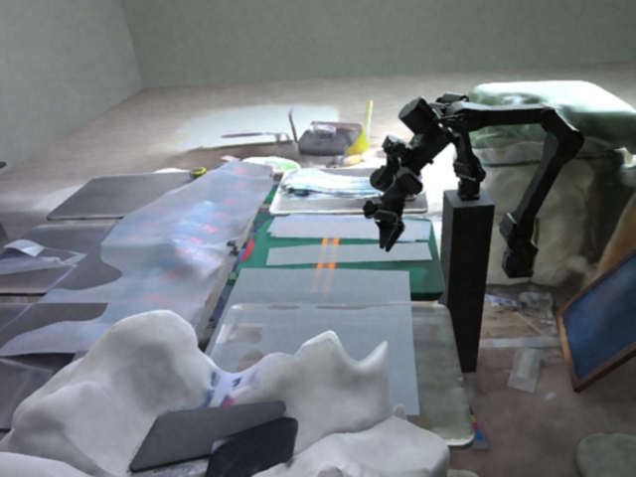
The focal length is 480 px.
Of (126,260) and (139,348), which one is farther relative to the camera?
(126,260)

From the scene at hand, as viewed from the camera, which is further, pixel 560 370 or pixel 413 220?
pixel 560 370

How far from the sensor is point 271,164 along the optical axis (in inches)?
116.39

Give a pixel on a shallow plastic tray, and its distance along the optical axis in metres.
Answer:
(452, 424), 0.903 metres

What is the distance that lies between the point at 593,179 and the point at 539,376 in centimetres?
88.6

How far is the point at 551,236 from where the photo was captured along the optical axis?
2303mm

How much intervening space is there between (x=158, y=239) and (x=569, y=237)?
1861 mm

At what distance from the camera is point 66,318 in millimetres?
1272

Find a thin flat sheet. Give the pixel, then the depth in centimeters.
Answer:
[412,249], 143.2 centimeters

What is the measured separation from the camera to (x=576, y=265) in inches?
90.67

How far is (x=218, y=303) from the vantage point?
7.536 feet

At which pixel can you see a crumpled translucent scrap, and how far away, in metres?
(530, 302), 2.359 metres

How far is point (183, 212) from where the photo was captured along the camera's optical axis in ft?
5.66

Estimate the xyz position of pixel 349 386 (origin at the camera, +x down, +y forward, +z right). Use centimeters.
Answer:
(22.7, 74.1, 4.8)

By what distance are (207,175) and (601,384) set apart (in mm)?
1772

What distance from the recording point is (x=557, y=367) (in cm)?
202.1

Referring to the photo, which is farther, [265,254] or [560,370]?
[560,370]

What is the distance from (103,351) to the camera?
29.03 inches

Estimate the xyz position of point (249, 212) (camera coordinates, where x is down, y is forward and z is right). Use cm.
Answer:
(-9.2, 168.8, -23.8)

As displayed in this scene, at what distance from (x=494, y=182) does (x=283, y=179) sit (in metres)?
0.98
